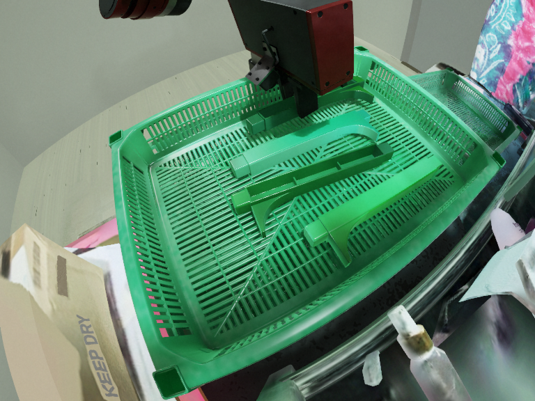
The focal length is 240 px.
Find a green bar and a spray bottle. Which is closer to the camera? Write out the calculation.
Green bar: pixel (281, 110), depth: about 30.5 cm
Spray bottle: pixel (425, 358), depth: about 12.9 cm
Depths: 12.9 < 30.5
Closer to the camera: spray bottle
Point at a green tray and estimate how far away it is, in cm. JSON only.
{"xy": [171, 364], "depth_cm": 12.5}
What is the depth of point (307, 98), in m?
0.27
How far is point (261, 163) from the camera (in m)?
0.27
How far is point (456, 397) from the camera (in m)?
0.10
